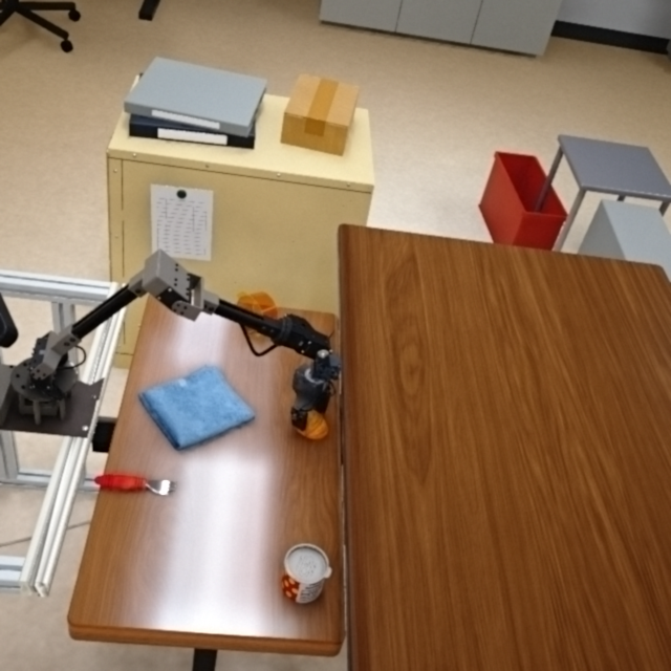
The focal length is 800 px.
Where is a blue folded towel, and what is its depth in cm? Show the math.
Location: (184, 419)
Edge pixels: (156, 423), (233, 391)
Span in the image = sqrt((233 - 156)^2 + (423 - 391)^2) = 83 px
Actual span: about 15.2 cm
Depth = focal length * actual span / span in the image = 800 * 15.2 / 83 = 146.5 cm
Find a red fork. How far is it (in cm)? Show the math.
Location: (163, 484)
Edge pixels: (94, 478), (172, 487)
Span in the image = sqrt((172 - 94)^2 + (487 - 478)^2) = 79 px
Actual span: about 12.1 cm
Depth = focal length * actual span / span in the image = 800 * 12.1 / 79 = 122.5 cm
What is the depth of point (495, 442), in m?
1.322
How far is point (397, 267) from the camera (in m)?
1.638
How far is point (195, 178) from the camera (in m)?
1.902
